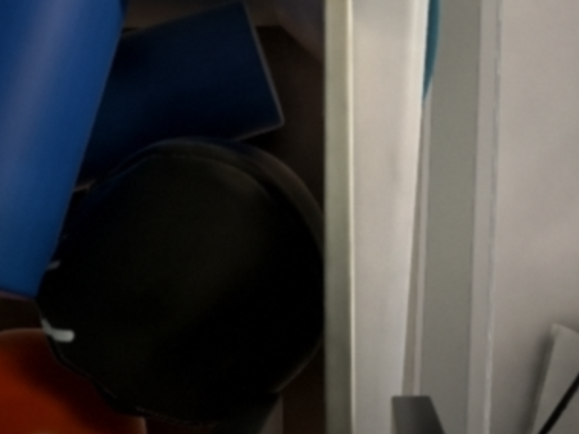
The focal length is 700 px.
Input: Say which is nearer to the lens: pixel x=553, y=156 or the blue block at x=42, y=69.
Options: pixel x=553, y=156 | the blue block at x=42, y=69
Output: the blue block at x=42, y=69
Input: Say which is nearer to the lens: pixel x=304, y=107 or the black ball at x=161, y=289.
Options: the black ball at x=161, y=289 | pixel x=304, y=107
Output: the black ball at x=161, y=289
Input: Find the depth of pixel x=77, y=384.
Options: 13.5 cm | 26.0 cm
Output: 13.5 cm
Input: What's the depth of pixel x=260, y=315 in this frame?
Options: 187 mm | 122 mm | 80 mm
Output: 122 mm
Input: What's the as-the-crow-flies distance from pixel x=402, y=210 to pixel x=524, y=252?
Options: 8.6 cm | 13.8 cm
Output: 13.8 cm
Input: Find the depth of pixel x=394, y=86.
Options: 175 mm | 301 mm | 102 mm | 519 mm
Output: 175 mm
